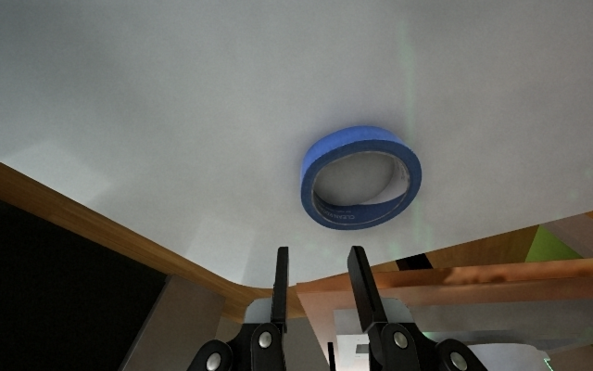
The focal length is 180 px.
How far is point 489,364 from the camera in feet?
0.884

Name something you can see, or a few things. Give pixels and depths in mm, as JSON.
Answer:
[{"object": "blue masking tape", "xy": [385, 210], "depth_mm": 162}]

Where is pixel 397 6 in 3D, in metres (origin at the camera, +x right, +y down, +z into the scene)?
(0.054, -0.095, 0.095)

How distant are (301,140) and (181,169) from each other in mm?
112

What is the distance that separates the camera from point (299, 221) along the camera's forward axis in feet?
0.674

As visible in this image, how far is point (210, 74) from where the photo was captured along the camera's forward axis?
0.377 feet

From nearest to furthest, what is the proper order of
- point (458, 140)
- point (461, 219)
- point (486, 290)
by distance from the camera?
point (458, 140) → point (461, 219) → point (486, 290)

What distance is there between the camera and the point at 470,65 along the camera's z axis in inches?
4.36

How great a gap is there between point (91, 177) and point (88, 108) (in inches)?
3.00

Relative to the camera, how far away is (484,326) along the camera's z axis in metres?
0.290

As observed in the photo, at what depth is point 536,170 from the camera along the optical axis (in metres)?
0.159

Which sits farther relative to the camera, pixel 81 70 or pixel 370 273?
pixel 81 70

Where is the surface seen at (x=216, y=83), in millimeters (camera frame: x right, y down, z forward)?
(-53, -68, 118)

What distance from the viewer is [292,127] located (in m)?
0.136

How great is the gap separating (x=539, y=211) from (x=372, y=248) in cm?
17.7

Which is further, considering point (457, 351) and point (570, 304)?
point (570, 304)

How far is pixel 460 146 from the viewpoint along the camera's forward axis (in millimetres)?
145

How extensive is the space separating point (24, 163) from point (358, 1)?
0.293 meters
